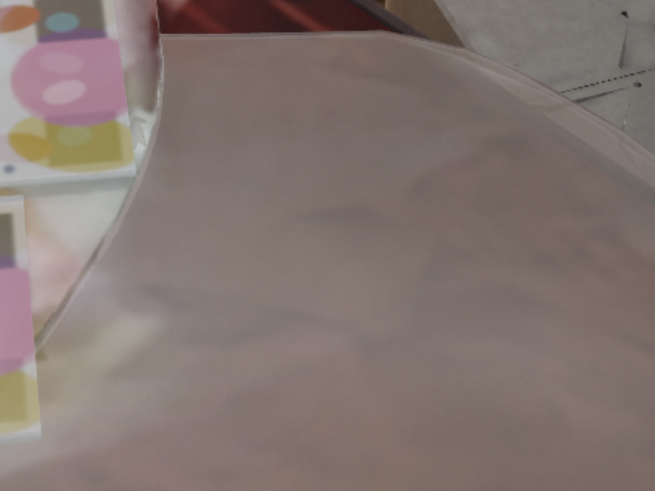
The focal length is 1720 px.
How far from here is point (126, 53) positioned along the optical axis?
0.321 metres

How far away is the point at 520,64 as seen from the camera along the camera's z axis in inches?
34.72

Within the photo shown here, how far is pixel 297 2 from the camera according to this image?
34.7 cm

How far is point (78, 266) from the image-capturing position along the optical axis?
0.950ft
